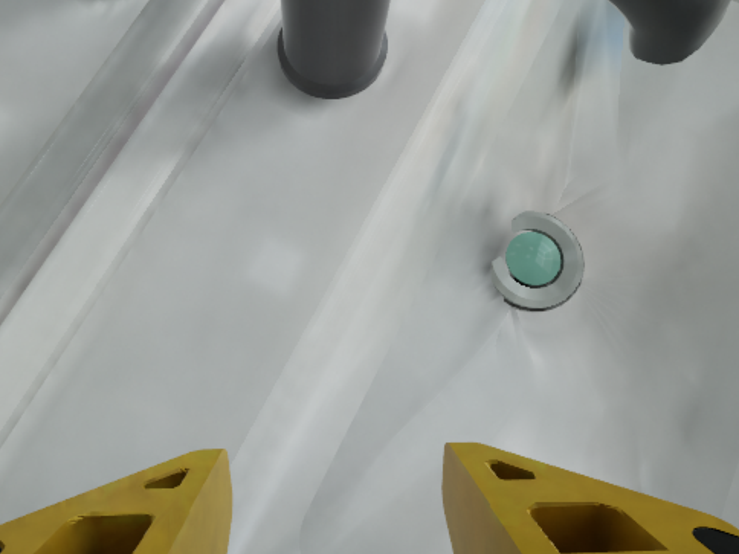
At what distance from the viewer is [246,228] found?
0.680 feet

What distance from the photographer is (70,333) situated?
0.628 ft

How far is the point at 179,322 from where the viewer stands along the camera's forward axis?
198 millimetres

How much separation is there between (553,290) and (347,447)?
0.151 metres

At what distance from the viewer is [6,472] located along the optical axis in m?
0.183

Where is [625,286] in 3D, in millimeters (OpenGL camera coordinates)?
(150, -3, -349)

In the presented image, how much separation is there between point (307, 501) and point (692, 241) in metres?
0.274

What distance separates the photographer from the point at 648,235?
14.03 inches

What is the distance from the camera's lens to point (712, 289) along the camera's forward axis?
345mm

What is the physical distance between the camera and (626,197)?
1.180 feet

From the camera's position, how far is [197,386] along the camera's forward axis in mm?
195

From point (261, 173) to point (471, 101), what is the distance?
0.106m

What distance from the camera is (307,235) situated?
209mm

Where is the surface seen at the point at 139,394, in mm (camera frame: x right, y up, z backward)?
(-85, -42, -192)

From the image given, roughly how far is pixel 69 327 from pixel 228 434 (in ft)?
0.230

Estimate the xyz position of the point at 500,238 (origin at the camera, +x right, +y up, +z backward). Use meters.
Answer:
(0.075, 0.025, -0.339)
